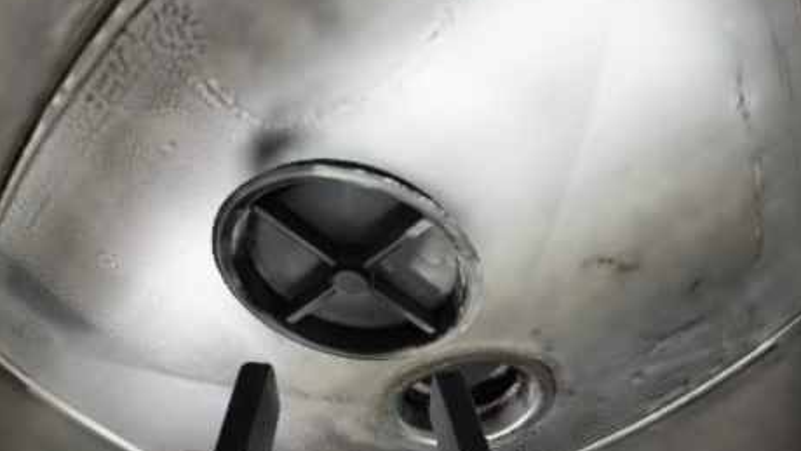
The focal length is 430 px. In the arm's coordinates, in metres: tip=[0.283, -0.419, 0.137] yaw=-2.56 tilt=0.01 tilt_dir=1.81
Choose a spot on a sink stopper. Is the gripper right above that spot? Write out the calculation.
Sink stopper: at (286, 265)
Where the gripper would land: (358, 286)
Gap right in the picture ≈ -0.028 m
Gap up in the picture ≈ -0.004 m
Picture right, in the arm's axes = (cos(yaw), sin(yaw)) = (cos(-2.56), sin(-2.56)) = (-0.836, -0.549)
Picture up, in the arm's axes = (-sin(yaw), cos(yaw)) = (0.549, -0.836)
Move = gap right × picture right + gap up × picture up = -0.028 × (-0.836, -0.549) + (-0.004) × (0.549, -0.836) = (0.021, 0.019) m
New position = tip + move = (0.283, -0.419) + (0.021, 0.019) = (0.304, -0.400) m
Distance to move = √(0.021² + 0.019²) = 0.028 m
Lined up (within 0.02 m)? 0.028 ≥ 0.02, so no
